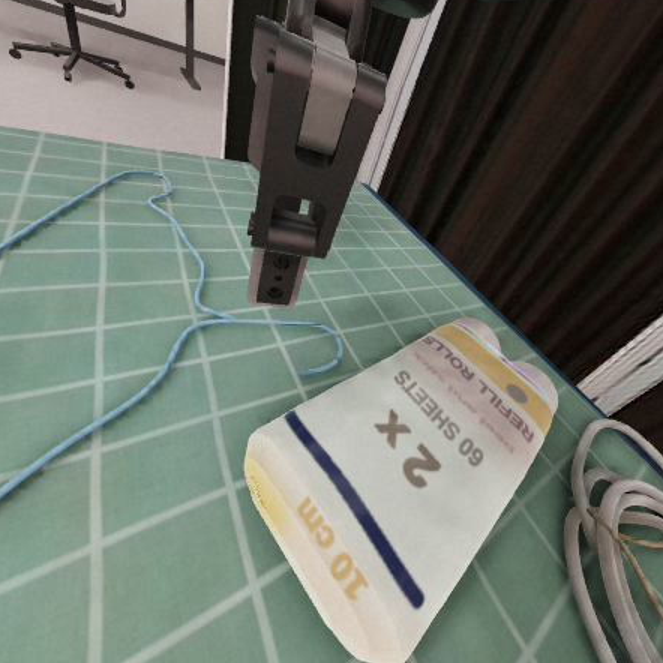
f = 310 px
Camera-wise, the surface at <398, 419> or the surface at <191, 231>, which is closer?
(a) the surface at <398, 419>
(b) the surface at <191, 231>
a

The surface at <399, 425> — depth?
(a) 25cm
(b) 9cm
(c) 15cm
c

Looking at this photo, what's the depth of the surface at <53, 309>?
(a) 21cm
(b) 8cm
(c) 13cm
a

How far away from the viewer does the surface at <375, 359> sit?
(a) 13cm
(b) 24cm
b

